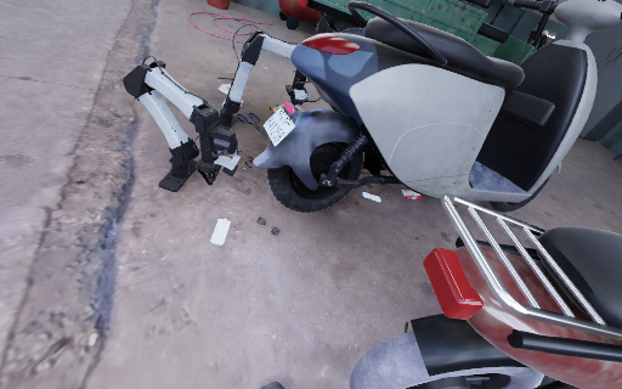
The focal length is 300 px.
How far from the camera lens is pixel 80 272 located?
32.39 inches

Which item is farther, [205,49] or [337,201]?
[205,49]

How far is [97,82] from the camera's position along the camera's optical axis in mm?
1506

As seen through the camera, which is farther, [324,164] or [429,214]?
[429,214]

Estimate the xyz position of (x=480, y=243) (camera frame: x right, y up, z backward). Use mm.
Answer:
(266, -77, -475)

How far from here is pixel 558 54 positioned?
1275mm

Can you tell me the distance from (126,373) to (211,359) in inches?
7.23

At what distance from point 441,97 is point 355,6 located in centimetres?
38.9

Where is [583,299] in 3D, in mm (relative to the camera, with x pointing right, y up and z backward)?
(335, -129, -373)

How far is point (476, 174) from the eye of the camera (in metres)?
1.475

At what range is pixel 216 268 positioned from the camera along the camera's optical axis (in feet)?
3.050

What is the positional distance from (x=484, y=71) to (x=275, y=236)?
0.898 m

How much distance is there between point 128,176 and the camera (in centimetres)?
113.4

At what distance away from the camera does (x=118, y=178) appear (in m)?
1.113

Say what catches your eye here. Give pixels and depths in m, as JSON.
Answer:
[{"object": "white number plate", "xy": [284, 124], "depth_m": 0.985}, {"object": "scooter", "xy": [396, 99], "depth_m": 0.922}, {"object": "white cover", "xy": [219, 229], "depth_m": 1.039}]

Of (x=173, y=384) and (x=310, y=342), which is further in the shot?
(x=310, y=342)

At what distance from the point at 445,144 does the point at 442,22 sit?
158.9 cm

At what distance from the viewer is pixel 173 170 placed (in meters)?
1.138
